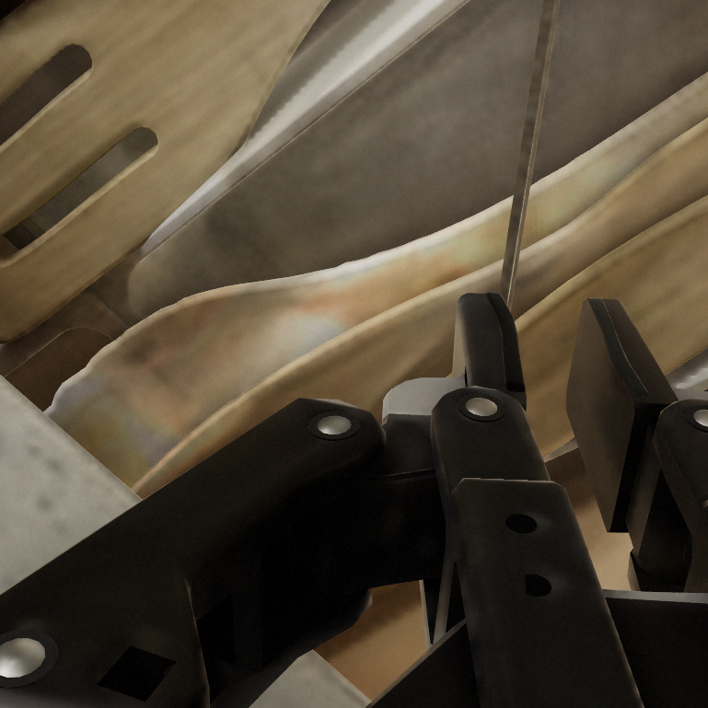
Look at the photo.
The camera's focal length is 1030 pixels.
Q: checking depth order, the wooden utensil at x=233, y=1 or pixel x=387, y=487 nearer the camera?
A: pixel x=387, y=487
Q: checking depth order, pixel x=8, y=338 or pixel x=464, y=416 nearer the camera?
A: pixel x=464, y=416
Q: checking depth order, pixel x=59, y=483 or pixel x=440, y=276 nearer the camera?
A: pixel x=59, y=483
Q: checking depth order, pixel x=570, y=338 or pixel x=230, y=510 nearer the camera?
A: pixel x=230, y=510
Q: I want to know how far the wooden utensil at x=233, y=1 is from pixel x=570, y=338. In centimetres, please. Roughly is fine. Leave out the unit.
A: 10
